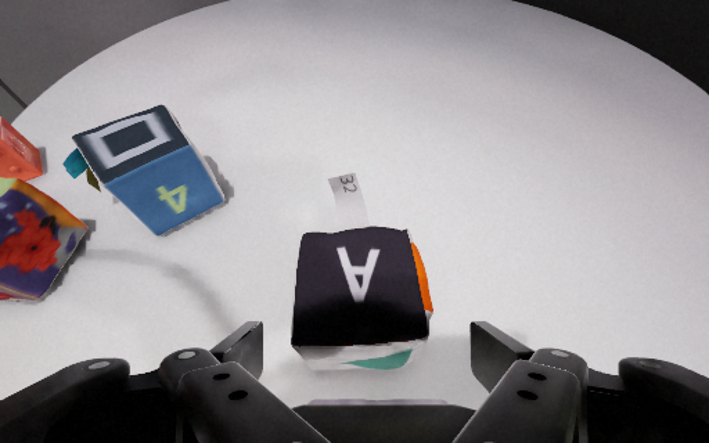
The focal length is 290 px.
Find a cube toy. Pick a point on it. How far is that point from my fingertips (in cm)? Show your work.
Where the fingertips would meet: pixel (365, 332), depth: about 13.6 cm
Cube toy: pixel (356, 313), depth: about 16.3 cm
Ahead = object depth - fingertip depth = 16.3 - 13.6 = 2.7 cm
Right of the fingertips: about -0.4 cm
Down from the fingertips: about 0.0 cm
Distance = sqrt(ahead^2 + right^2 + down^2) = sqrt(2.7^2 + (-0.4)^2 + 0.0^2) = 2.7 cm
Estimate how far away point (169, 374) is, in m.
0.068
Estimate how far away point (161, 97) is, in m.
0.439
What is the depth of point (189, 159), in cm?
25.9
